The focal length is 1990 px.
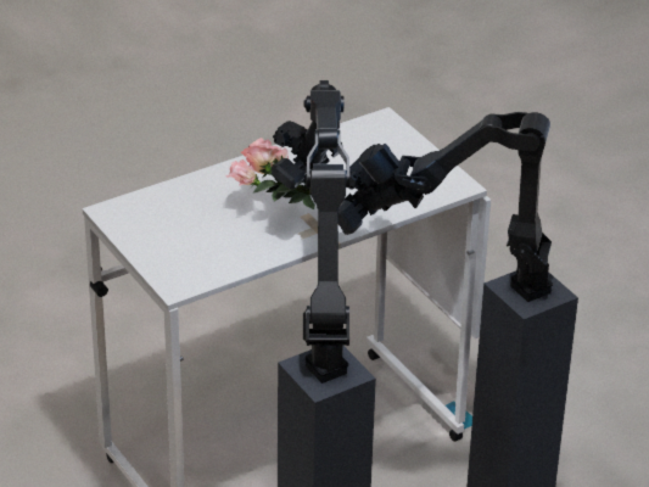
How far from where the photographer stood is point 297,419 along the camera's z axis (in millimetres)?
3936

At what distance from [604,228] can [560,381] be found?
1393 millimetres

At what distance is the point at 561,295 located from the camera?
4121 millimetres

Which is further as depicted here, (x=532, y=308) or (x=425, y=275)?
(x=425, y=275)

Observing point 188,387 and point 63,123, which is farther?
point 63,123

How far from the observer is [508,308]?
409.5 centimetres

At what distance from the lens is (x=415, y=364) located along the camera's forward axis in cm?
507.5

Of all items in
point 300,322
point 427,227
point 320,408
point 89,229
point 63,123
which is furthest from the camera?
point 63,123

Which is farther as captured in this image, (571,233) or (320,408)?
(571,233)

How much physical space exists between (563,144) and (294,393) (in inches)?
86.79

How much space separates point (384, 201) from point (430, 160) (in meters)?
0.143

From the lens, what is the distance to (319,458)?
393.6cm

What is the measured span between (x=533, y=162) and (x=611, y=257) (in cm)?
159.1

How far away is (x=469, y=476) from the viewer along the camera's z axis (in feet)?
14.676

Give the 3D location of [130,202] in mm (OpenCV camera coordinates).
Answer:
(-424, -89, 4352)

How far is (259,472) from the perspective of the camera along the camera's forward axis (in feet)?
15.567

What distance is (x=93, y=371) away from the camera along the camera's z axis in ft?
16.499

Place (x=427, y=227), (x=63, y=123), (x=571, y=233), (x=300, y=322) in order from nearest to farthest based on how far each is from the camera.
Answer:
(x=427, y=227), (x=300, y=322), (x=571, y=233), (x=63, y=123)

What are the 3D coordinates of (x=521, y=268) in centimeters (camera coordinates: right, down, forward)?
(40.1, 5.1, 405.2)

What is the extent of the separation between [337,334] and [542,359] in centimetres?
52.5

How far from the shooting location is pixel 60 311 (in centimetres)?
522.2

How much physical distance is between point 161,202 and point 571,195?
1.704 metres

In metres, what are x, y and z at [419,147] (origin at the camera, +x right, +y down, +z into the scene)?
(0.217, -0.218, 4.544)
